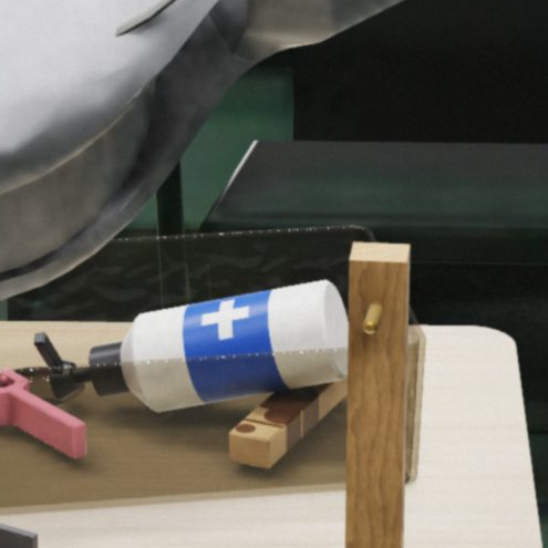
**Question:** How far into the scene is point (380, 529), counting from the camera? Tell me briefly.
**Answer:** 1.27 m from the camera.

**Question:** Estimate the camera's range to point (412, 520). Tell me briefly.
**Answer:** That's 1.39 m.

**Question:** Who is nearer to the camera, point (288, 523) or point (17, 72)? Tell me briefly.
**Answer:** It's point (17, 72).

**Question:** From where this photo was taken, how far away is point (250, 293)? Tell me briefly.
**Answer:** It's roughly 1.47 m from the lens.

